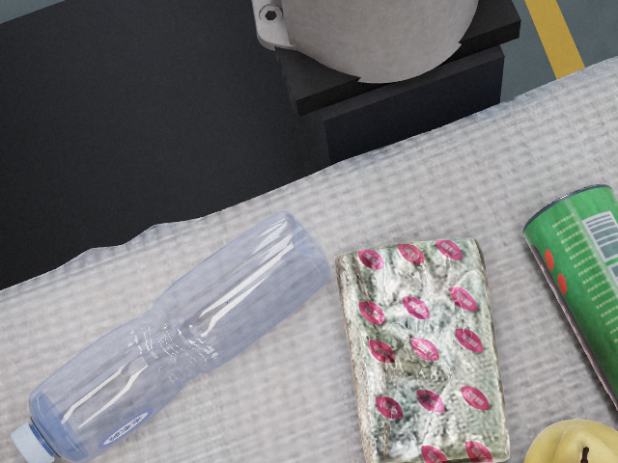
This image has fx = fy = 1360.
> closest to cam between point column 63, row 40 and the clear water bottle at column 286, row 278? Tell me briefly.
Pretty sure it's the clear water bottle at column 286, row 278.
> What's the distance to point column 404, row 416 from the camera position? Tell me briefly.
Around 2.9 feet.
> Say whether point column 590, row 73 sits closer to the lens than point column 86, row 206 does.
Yes.
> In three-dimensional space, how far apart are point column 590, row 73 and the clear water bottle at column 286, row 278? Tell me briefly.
I'd say 0.9 feet.
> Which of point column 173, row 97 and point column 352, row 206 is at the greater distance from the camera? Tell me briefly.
Farther: point column 173, row 97
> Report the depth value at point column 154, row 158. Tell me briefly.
Maybe 5.3 feet.
